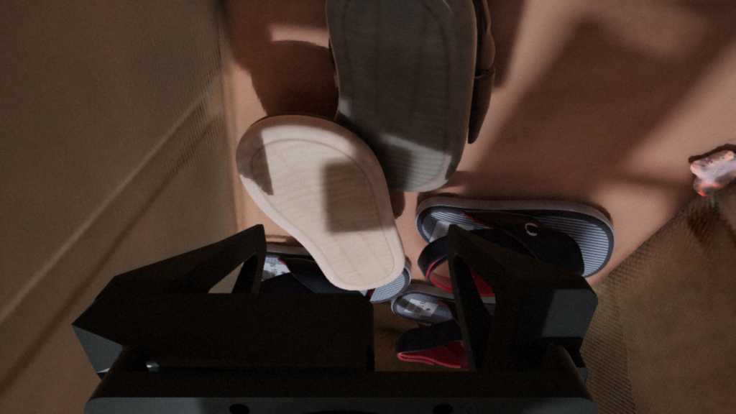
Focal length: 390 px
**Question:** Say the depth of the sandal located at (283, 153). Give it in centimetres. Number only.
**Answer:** 17.9

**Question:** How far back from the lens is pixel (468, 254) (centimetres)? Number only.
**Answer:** 14.5

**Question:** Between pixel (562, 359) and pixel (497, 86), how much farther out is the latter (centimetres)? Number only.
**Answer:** 11.4

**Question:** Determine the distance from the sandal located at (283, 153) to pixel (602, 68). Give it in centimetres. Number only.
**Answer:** 15.5

